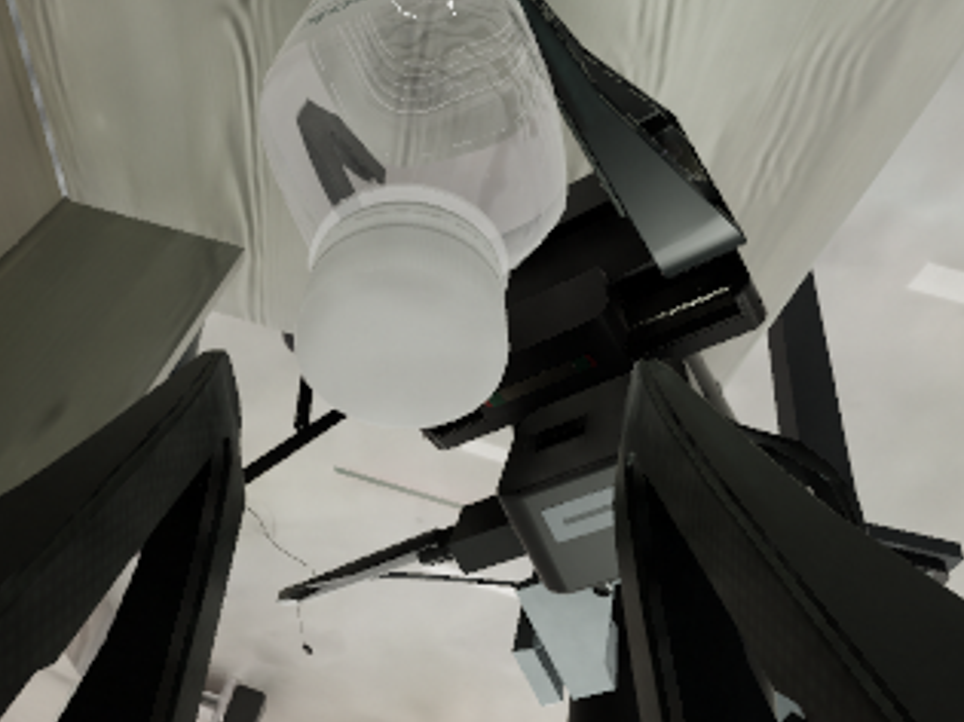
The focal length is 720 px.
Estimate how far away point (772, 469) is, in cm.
7.1
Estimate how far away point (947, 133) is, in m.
1.019
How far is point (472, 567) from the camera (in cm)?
15.7
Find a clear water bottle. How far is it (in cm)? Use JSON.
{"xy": [390, 62], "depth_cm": 13.1}
